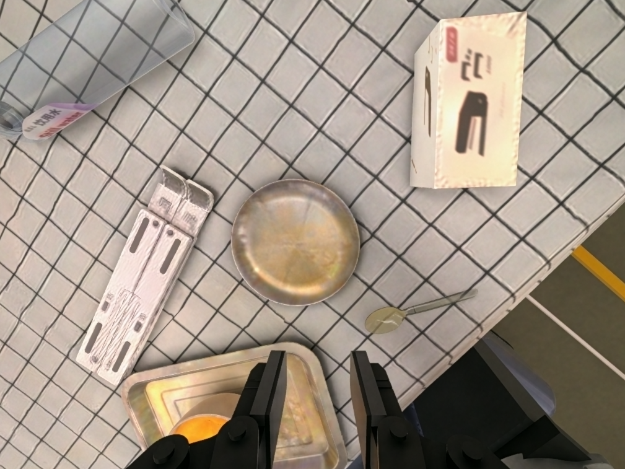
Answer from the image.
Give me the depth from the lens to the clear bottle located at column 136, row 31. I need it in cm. It's 20.8 centimetres away.
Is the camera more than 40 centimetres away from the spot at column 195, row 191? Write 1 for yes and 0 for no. 0
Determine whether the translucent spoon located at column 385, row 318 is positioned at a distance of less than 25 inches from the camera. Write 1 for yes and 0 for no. 1
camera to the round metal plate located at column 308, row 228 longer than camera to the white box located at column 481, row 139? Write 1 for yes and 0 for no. 1
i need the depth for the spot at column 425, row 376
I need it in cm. 30.5 centimetres, roughly.
